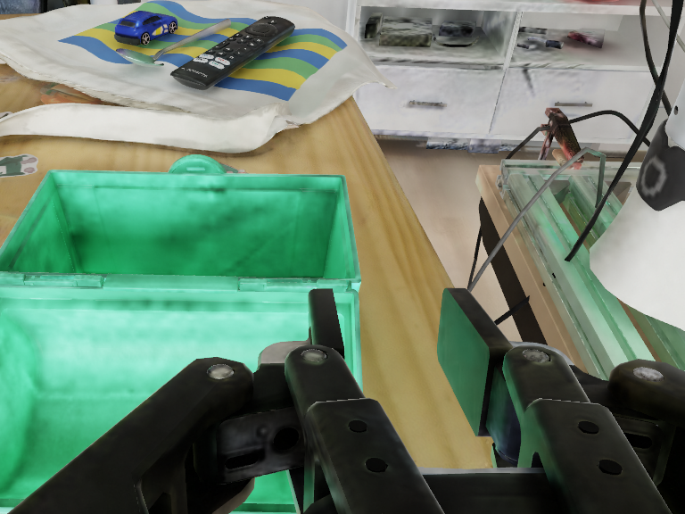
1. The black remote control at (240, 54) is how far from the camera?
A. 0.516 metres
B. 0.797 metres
A.
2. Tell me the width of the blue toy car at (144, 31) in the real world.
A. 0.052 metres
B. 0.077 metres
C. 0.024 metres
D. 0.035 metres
D.
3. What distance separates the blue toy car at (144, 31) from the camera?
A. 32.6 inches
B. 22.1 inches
B.
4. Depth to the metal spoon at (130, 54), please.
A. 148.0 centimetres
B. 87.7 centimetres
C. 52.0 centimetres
C.
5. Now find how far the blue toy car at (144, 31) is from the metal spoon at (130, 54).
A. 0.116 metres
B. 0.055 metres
B.
